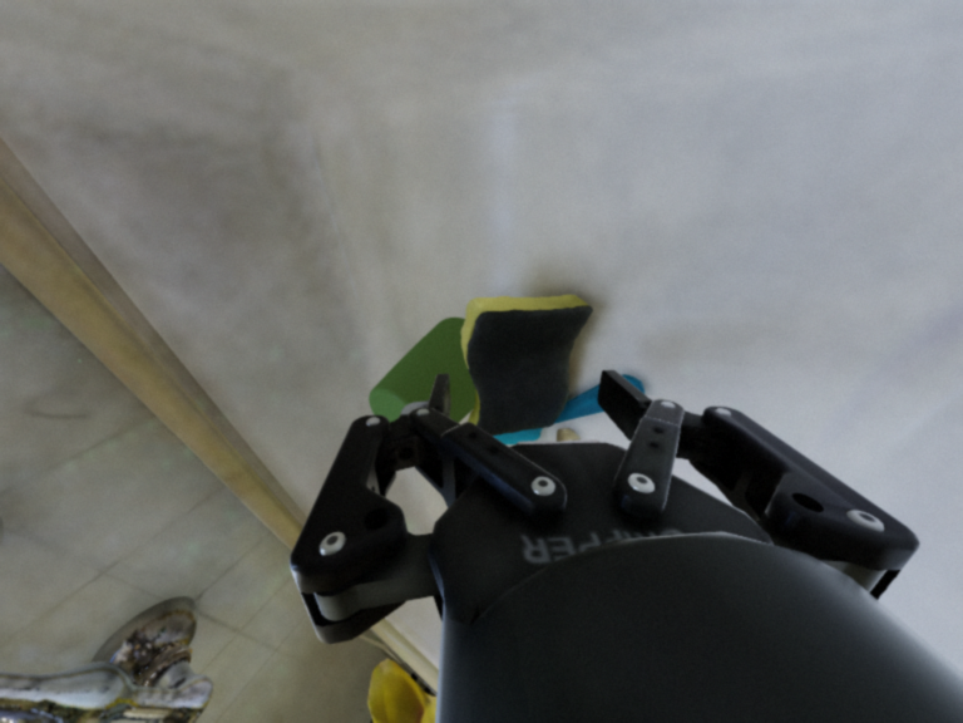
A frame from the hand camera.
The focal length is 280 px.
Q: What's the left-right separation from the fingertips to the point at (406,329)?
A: Left by 0.095 m.
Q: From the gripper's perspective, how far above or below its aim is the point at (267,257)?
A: Up by 0.067 m.
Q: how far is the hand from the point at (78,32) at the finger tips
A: 0.279 m.
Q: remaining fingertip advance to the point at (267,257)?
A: 0.110 m.
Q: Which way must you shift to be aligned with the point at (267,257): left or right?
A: Left.
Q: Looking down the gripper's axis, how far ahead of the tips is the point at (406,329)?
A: 0.126 m.
